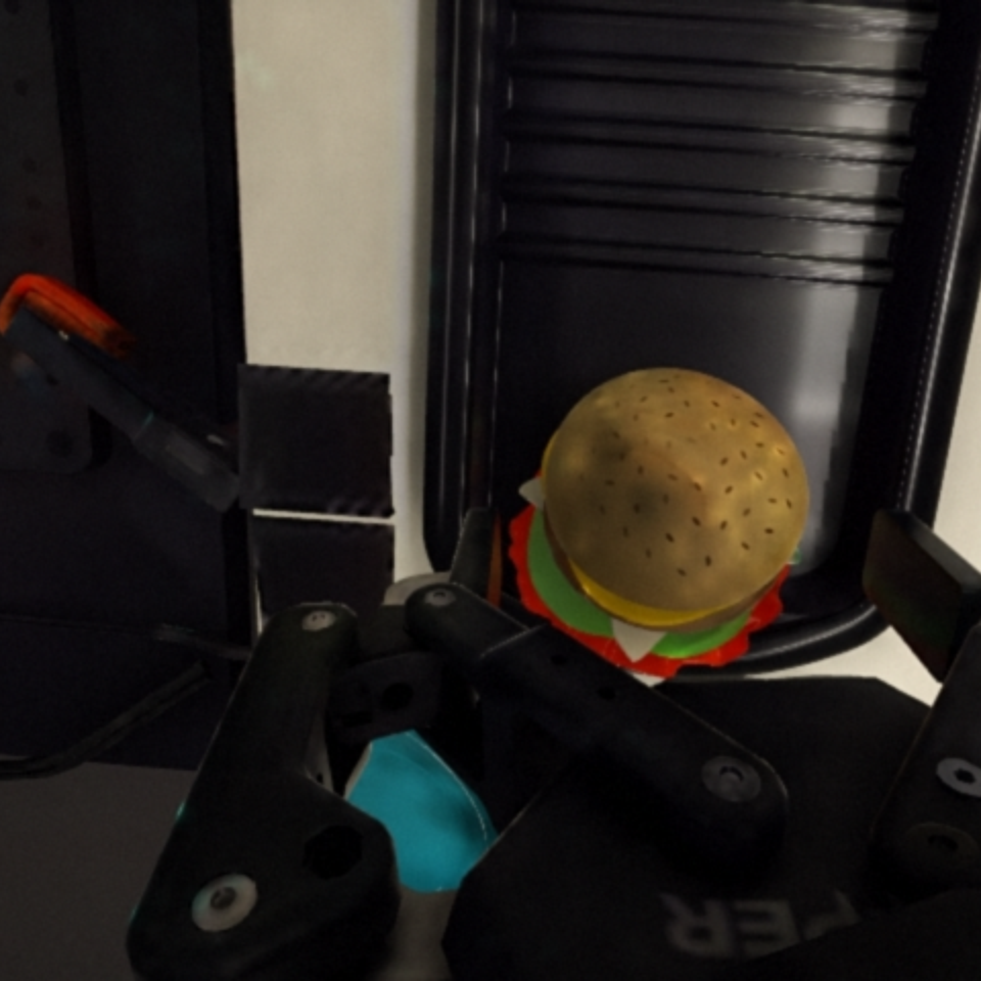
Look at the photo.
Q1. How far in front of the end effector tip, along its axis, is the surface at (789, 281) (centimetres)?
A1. 6.7 centimetres

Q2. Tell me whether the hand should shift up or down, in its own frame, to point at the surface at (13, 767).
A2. down

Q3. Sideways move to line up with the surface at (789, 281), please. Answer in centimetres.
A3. 4.5 centimetres right

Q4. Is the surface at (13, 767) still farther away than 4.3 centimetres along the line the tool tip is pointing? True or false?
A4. true

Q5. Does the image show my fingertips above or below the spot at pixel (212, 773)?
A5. above

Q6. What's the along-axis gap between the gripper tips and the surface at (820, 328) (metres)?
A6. 0.065 metres

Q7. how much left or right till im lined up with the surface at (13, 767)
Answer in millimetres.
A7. 255 millimetres left

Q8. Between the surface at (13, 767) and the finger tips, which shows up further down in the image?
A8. the surface at (13, 767)

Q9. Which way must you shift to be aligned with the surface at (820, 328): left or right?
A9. right

